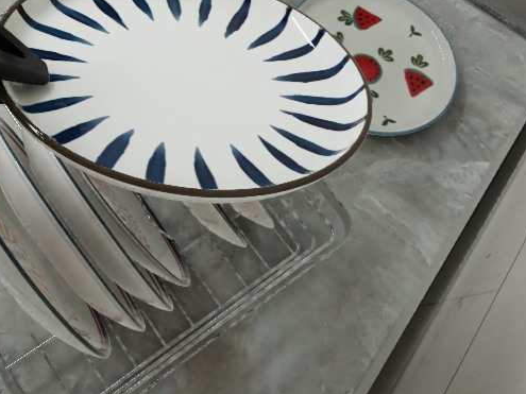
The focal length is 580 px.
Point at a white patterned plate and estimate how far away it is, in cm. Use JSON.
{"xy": [109, 263], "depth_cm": 38.1}
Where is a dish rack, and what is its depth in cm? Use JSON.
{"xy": [333, 203], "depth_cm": 48.7}
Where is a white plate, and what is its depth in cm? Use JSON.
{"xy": [272, 101], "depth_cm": 31.9}
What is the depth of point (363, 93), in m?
0.32
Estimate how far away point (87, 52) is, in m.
0.32
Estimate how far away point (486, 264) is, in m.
0.57
